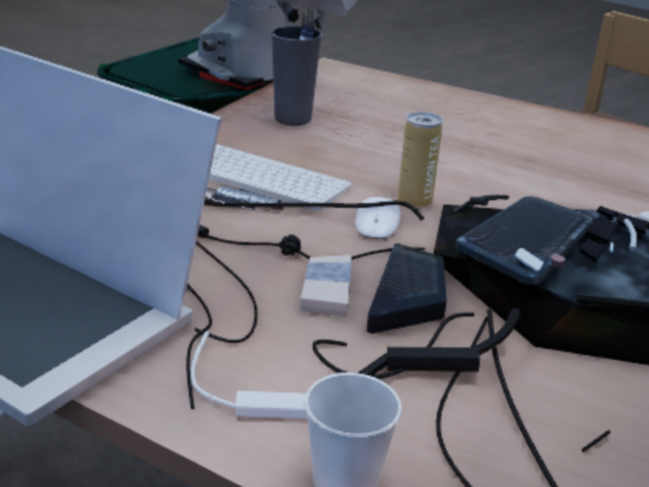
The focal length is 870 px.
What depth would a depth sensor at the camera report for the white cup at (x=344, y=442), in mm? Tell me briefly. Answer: Depth: 718 mm.
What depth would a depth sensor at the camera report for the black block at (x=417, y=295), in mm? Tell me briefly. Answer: Depth: 1027 mm.
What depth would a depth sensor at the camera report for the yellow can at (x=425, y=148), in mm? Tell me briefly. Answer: Depth: 1237 mm.
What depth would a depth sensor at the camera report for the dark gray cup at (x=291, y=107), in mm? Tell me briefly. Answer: Depth: 1523 mm.
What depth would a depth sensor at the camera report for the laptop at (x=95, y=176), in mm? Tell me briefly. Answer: Depth: 991 mm.
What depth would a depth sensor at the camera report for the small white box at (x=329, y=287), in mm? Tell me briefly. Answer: Depth: 1045 mm.
